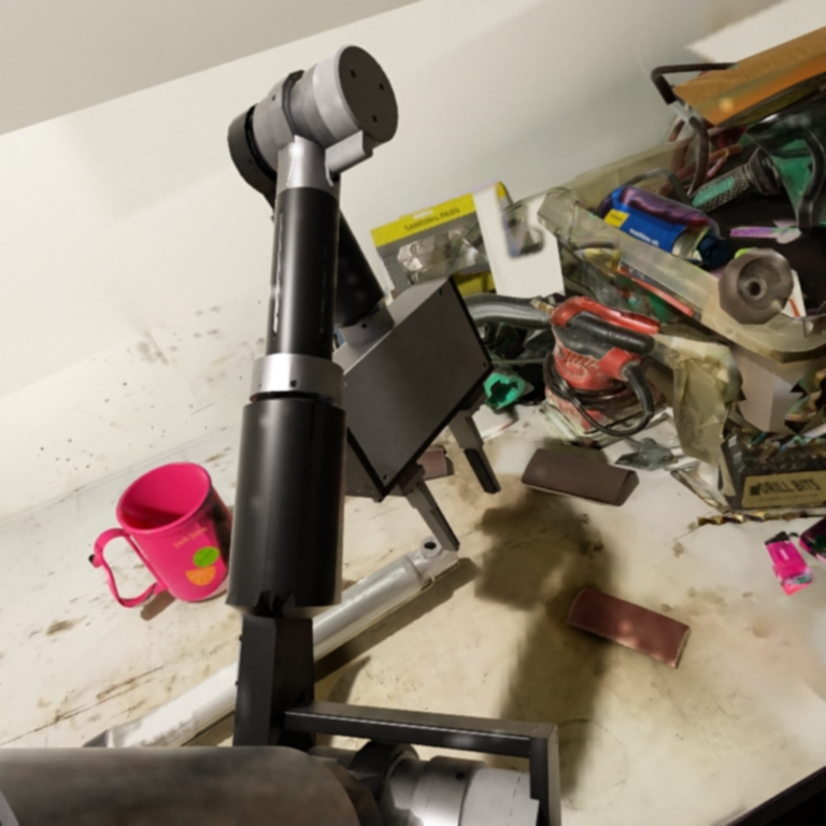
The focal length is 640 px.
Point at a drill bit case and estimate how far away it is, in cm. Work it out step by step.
Position in the image: (783, 458)
Edge pixels: (771, 432), (771, 508)
Apparent span = 508 - 432 = 76 px
Physical span ≈ 6.9 cm
Distance = focal length × physical span / apparent span = 640 × 6.9 / 76 = 58.1 cm
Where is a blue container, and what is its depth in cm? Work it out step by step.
Position in the image: (624, 207)
Edge pixels: (658, 247), (678, 202)
Apparent span = √((678 - 658)² + (247 - 202)²) = 49 px
Physical span ≈ 5.6 cm
Distance = focal length × physical span / apparent span = 640 × 5.6 / 49 = 73.1 cm
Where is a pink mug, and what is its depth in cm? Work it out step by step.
Position in the image: (179, 507)
Edge pixels: (130, 484), (195, 601)
Apparent span = √((195 - 130)² + (601 - 484)²) = 134 px
Physical span ≈ 13.6 cm
Distance = focal length × physical span / apparent span = 640 × 13.6 / 134 = 65.0 cm
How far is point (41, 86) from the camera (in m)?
0.636
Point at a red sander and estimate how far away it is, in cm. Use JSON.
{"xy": [588, 394], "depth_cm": 66.2}
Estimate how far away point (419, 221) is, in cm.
84.3
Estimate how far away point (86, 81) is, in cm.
64.7
